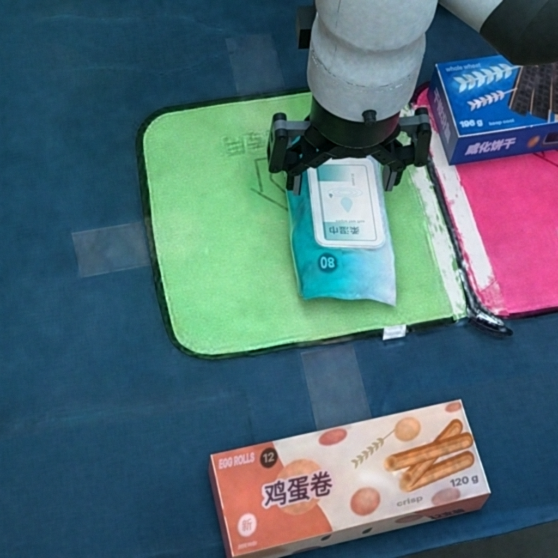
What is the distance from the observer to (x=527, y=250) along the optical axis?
1.02 m

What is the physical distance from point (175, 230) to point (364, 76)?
1.067 feet

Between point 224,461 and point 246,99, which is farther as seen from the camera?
point 246,99

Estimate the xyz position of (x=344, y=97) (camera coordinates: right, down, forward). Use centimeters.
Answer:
(5.0, -13.9, 77.9)

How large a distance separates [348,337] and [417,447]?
0.463 ft

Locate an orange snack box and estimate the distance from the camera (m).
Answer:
(314, 487), 0.852 m

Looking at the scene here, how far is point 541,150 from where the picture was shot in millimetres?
1074

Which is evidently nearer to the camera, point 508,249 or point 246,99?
point 508,249

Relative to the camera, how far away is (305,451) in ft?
2.84

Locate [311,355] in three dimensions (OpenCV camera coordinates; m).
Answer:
(0.031, 0.072, 0.961)

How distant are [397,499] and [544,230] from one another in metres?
0.34

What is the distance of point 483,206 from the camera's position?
104.2 centimetres

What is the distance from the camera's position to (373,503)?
2.783ft

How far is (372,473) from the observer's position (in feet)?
2.82

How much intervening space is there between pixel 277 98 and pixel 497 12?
0.41 meters

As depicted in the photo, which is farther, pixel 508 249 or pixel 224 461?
pixel 508 249

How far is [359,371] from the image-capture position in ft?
3.14

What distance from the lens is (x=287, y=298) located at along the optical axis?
0.98m
